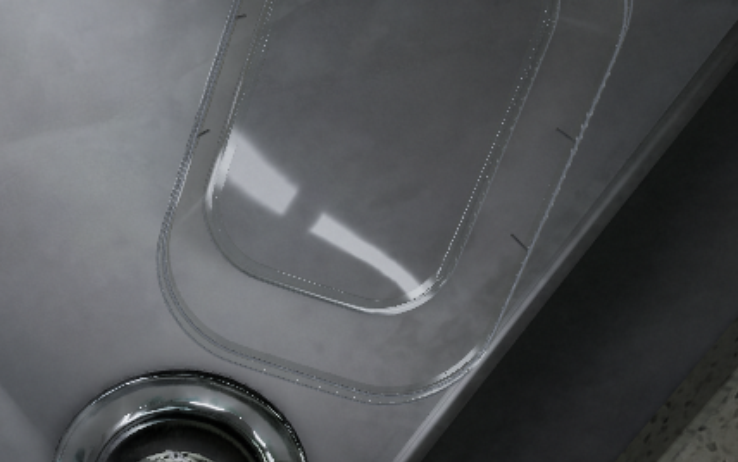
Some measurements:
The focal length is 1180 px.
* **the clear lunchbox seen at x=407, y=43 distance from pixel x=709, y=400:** 0.185 metres
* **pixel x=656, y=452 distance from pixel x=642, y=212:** 0.130 metres
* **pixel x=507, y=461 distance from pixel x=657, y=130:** 0.147 metres
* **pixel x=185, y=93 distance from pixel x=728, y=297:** 0.220 metres
